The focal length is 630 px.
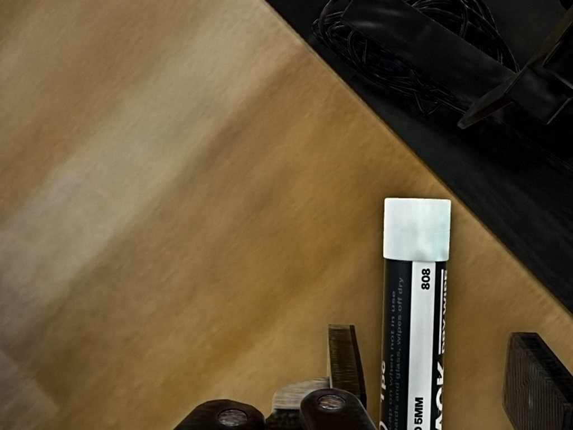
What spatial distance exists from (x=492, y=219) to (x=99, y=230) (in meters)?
0.804

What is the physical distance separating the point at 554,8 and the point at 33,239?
35.55 inches

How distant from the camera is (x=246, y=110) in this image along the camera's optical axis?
0.617 feet

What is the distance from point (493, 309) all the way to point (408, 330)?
0.033m

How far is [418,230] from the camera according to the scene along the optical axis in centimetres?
16.7

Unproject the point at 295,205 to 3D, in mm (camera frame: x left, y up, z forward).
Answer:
(-3, 3, 188)

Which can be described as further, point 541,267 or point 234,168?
point 541,267

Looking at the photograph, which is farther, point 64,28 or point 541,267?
point 541,267

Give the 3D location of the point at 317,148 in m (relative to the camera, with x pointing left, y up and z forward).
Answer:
(-0.009, 0.020, 0.187)

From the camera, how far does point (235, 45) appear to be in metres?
0.188

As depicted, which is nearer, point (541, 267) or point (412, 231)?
point (412, 231)

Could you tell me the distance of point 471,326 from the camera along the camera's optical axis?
0.608 feet

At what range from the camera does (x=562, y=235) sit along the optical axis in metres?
0.906

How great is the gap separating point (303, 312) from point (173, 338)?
4.0 centimetres

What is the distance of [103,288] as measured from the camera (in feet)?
0.626

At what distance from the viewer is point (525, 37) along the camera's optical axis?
907mm

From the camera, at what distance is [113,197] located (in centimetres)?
19.0

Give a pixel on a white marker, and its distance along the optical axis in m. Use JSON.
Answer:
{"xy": [413, 375], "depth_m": 0.168}
